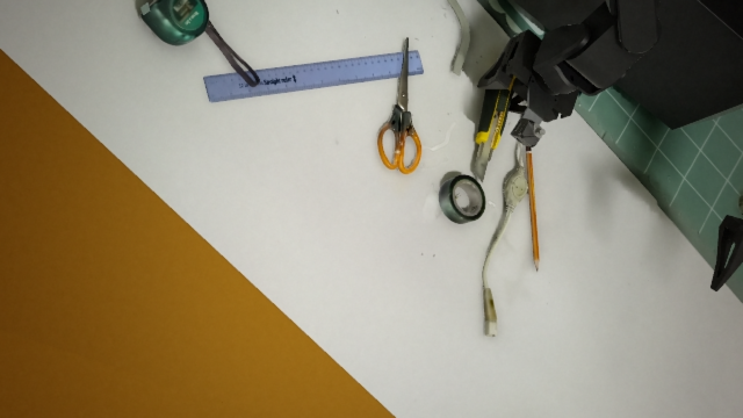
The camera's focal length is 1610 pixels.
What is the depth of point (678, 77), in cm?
206.3
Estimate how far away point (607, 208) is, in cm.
209.5
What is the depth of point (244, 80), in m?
1.799
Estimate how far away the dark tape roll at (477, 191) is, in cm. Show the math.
Real size ≈ 5.5 cm
Opposite edges: (454, 177), (469, 221)
Size in the image = √((469 − 454)² + (221 − 177)²) = 46 px
Distance = focal length × real size / size in the image = 1610 × 5.5 / 46 = 192.5 cm
